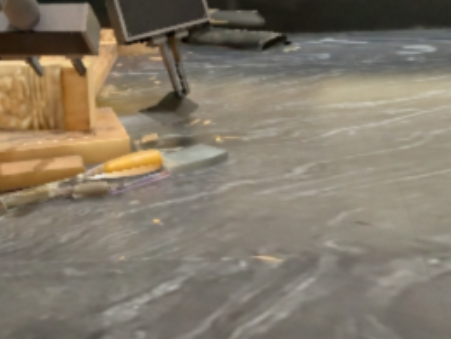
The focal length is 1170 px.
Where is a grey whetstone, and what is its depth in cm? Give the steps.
Position in the image: (192, 158)
Edge pixels: (160, 164), (224, 150)
Span in the image = sqrt((224 - 160)^2 + (164 - 150)^2) = 66 px
Physical span: about 10.1 cm
Depth = focal length * physical span / span in the image = 1170 * 10.1 / 66 = 179.0 cm
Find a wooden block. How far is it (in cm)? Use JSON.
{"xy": [9, 179], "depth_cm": 164.8}
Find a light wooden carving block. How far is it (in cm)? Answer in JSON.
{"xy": [26, 106], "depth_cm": 179.1}
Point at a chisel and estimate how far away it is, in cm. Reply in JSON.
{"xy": [130, 168], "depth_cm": 166.7}
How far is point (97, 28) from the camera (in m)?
1.57
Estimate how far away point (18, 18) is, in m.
1.48
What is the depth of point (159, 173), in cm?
166.0
